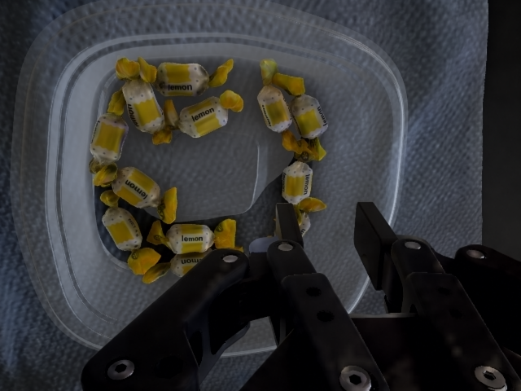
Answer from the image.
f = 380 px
Q: Where do I need to move, side to side and up and down, to be pointing at the point at (431,117)? (in centimeters) Use a full sentence.
A: The sideways and vertical offset from the gripper's axis to the point at (431,117) is 8.0 cm to the right and 3.0 cm up.
Q: I'm aiming for the sweet at (128,180): left or right from here? Use a full sentence.
A: To line up with the sweet at (128,180), the gripper must shift left.
Q: How far past the fingertips, in the pointing direction, is the sweet at (128,180)? (in centimeters) Use a full sentence.
A: Only counting the approach direction, the sweet at (128,180) is forward of the fingertip plane by 3.8 cm.
Q: Is the point at (444,69) at a distance of less than 29 cm from the tips of the gripper fingers? (yes/no)
A: Yes.
Q: With depth held fixed, what translation aligns the gripper with the point at (458,241)? (in centimeters) Use a full sentence.
A: For the TCP to aim directly at the point at (458,241), the required in-plane correction is 12.3 cm to the right and 6.5 cm down.
